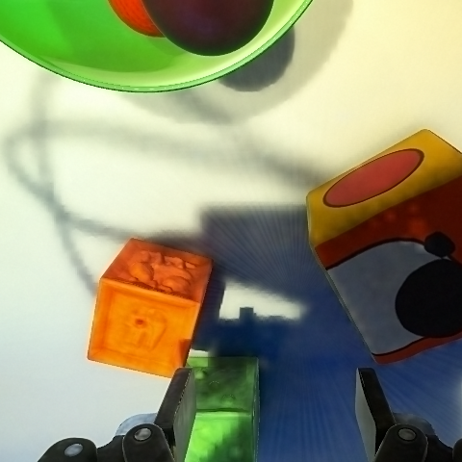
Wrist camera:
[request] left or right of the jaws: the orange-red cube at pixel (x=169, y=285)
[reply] left
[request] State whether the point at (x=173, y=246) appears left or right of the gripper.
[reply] left
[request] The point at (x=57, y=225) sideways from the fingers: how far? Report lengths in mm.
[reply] 135 left
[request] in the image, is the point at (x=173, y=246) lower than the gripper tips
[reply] no
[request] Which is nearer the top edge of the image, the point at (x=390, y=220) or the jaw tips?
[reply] the point at (x=390, y=220)
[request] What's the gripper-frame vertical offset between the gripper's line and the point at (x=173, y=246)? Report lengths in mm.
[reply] 29 up
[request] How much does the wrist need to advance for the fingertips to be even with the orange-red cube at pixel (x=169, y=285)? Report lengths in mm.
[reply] 63
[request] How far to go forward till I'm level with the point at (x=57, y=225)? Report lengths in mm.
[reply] 101
